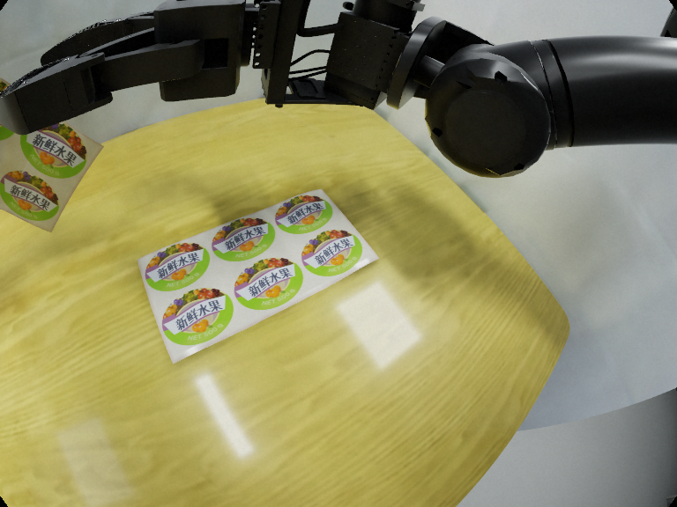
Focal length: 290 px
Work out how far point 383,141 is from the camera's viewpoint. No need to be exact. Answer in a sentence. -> In this image, the depth of point 383,141 is roughly 17 in.
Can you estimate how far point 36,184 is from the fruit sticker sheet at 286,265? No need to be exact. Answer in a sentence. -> Point 36,184 lies at a distance from the fruit sticker sheet at 286,265 of about 10 in.
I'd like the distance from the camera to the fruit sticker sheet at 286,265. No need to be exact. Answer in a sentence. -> The depth of the fruit sticker sheet at 286,265 is 11 in.
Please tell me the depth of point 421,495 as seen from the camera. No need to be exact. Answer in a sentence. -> From the viewpoint of this photo, point 421,495 is 7 in away.
